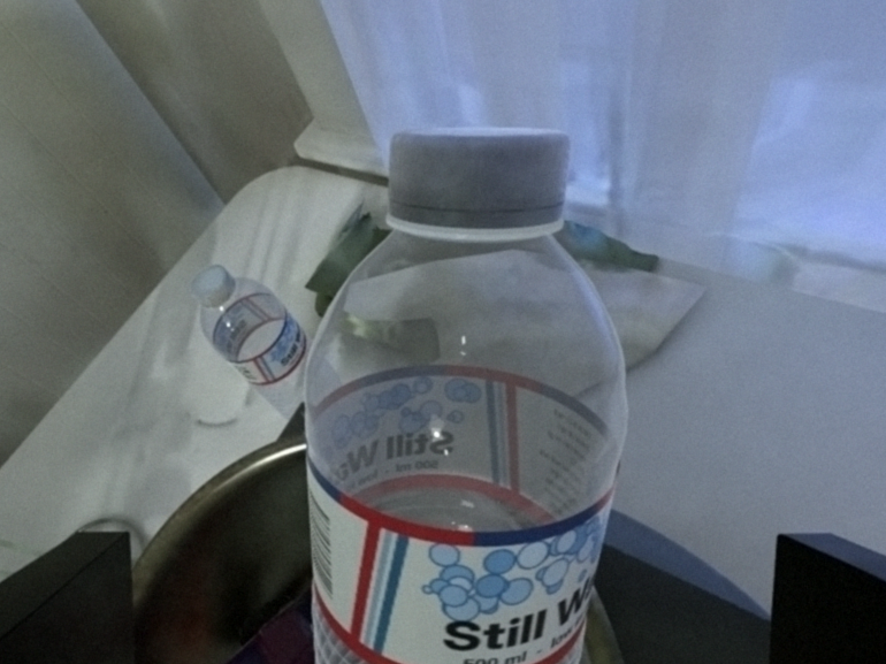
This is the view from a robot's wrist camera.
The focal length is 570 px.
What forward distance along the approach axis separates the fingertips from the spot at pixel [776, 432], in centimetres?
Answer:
For the fingertips to be even with the spot at pixel [776, 432], the arm must advance 31.2 centimetres.
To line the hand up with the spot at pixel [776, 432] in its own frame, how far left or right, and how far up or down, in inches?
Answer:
The alignment correction needed for the spot at pixel [776, 432] in gripper coordinates is 11.2 inches right and 1.4 inches down.
